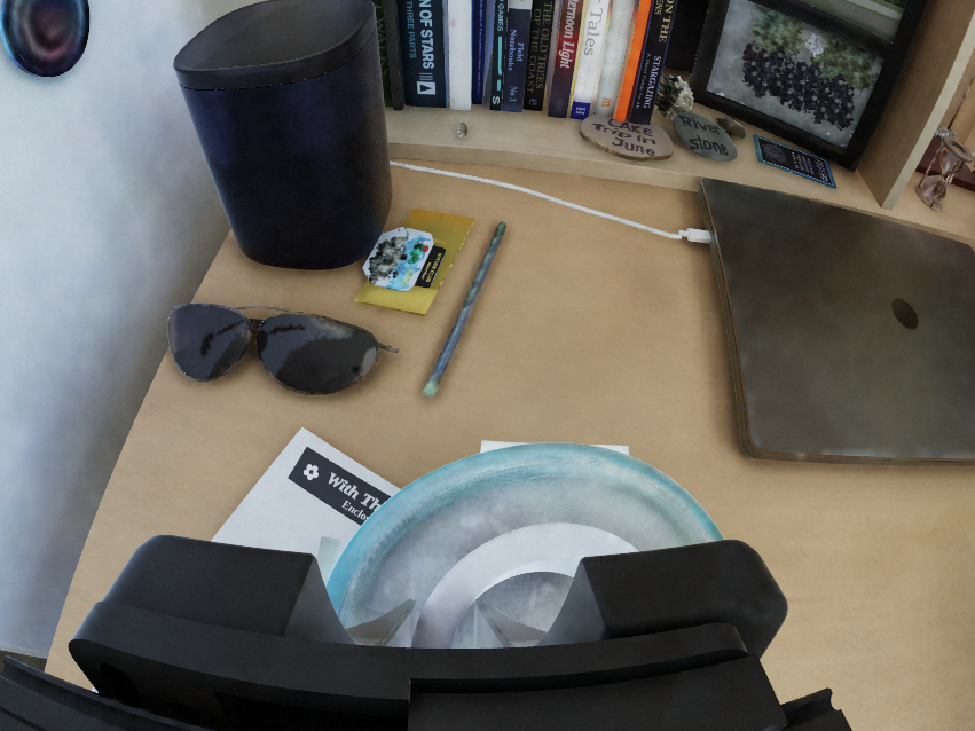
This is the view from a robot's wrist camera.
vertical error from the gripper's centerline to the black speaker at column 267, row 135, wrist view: 13.4 centimeters up
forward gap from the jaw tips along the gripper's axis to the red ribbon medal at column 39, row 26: 17.8 centimeters
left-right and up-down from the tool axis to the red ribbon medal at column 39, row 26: 26.8 centimeters left, 22.6 centimeters up
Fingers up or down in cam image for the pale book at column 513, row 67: up
